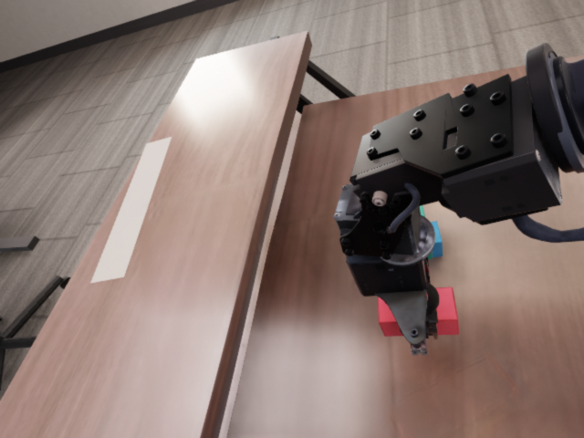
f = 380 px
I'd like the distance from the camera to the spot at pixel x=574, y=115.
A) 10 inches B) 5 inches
B) 5 inches
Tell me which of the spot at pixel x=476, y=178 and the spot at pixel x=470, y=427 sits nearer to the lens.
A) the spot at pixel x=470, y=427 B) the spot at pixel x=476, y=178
B) the spot at pixel x=476, y=178
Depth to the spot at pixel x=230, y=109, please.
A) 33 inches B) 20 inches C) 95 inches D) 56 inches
B) 20 inches
